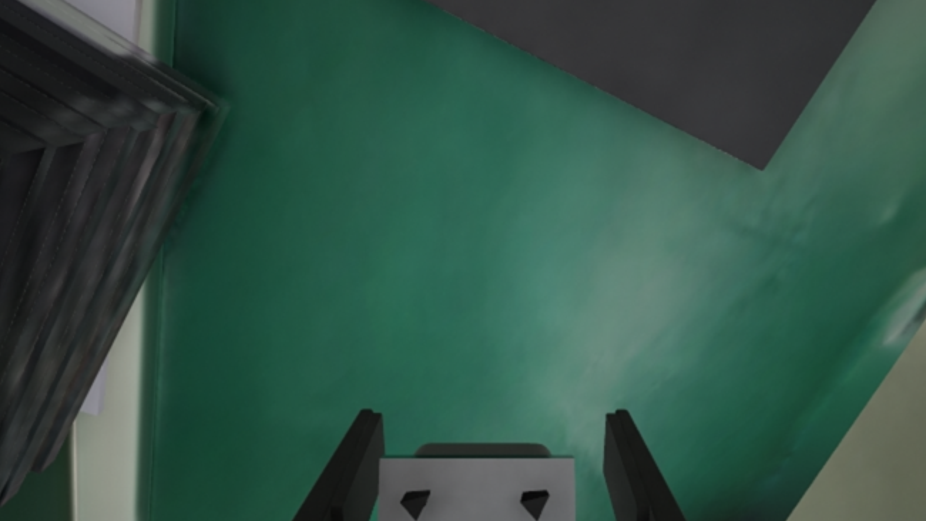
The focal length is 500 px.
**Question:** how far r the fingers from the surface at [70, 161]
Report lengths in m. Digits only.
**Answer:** 0.156

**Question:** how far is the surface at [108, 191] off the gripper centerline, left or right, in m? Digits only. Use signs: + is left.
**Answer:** +0.140

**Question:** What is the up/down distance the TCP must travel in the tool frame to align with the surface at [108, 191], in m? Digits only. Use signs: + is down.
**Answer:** -0.077

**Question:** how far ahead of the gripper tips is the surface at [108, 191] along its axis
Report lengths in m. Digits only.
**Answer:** 0.038

